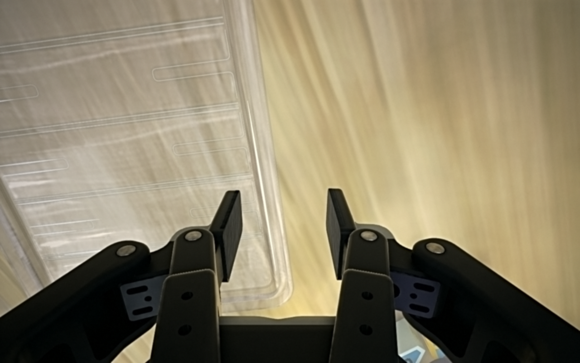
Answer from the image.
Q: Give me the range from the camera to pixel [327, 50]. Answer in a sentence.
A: The camera is 20.0 centimetres from pixel [327, 50].
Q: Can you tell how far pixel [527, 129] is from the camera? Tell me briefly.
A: 22.2 centimetres.
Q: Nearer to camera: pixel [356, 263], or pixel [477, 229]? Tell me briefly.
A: Pixel [356, 263], by the look of it.
